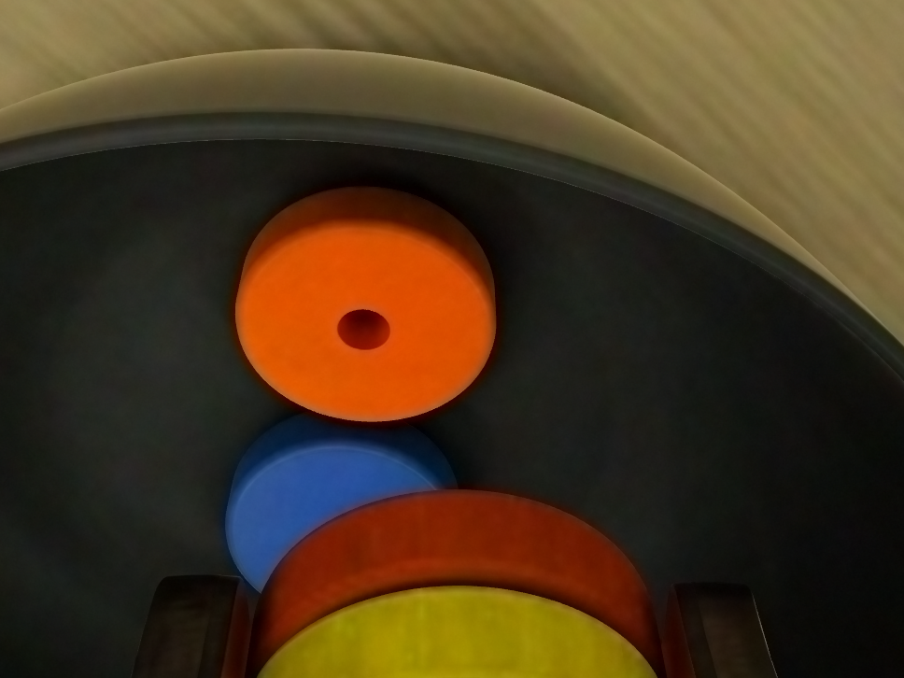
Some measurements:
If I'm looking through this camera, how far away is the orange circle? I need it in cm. 18.0 centimeters.
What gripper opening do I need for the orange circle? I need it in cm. 3.6 centimeters.
